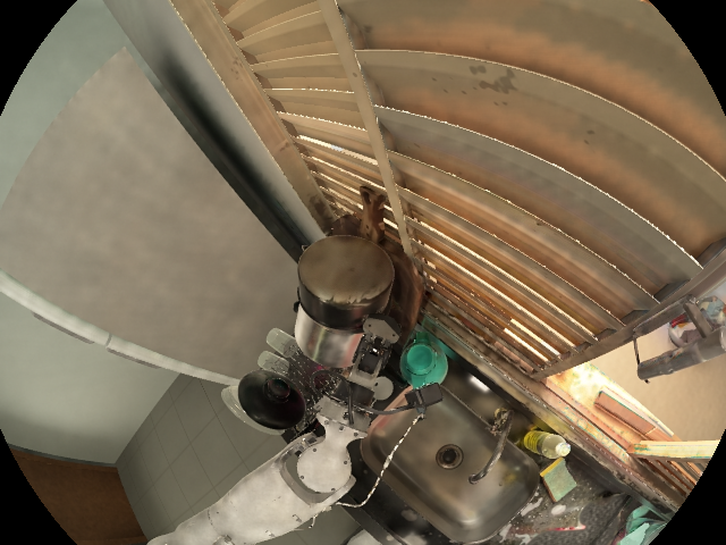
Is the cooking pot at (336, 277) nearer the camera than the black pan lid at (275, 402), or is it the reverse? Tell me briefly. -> The cooking pot is in front.
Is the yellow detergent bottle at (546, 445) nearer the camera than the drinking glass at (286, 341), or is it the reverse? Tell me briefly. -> The yellow detergent bottle is in front.
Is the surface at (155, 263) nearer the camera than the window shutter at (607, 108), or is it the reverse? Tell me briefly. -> The window shutter at (607, 108) is in front.
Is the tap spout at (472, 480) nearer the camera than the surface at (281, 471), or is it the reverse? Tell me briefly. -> The surface at (281, 471) is in front.
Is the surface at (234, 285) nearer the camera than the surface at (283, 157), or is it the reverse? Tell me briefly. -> The surface at (283, 157) is in front.
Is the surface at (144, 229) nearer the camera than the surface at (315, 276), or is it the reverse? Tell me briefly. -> The surface at (315, 276) is in front.
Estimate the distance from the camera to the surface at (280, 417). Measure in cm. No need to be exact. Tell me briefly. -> The surface at (280, 417) sits about 54cm away.
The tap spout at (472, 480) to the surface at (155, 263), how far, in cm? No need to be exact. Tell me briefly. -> Straight line: 92cm.
